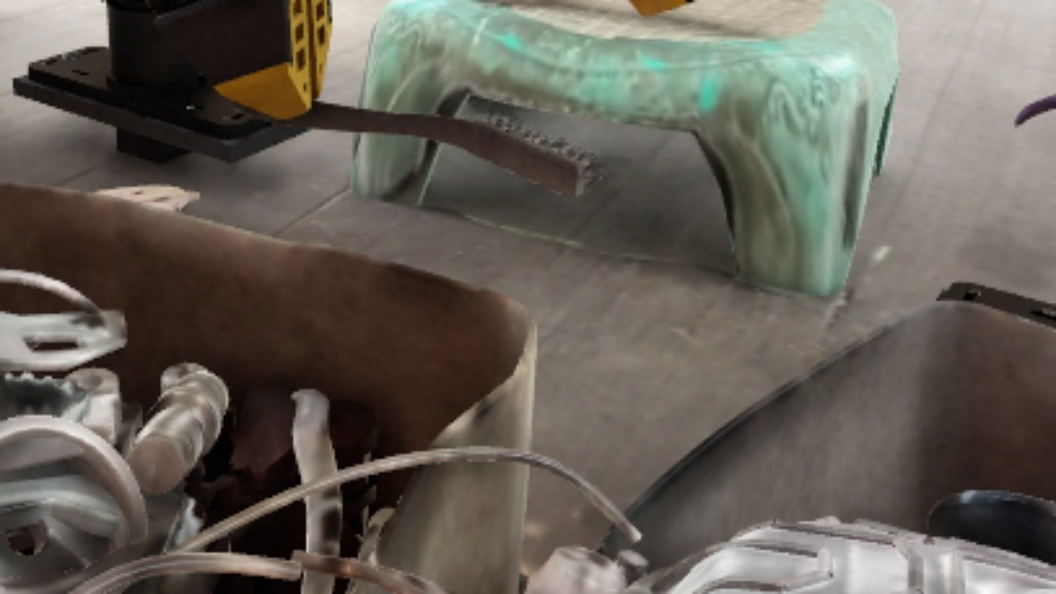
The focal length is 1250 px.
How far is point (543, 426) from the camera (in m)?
0.579
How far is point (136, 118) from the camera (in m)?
0.831
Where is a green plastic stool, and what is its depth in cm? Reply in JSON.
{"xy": [722, 71], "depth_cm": 69.7}
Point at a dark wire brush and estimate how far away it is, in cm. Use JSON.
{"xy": [512, 151], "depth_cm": 52.1}
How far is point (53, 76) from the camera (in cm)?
87.7
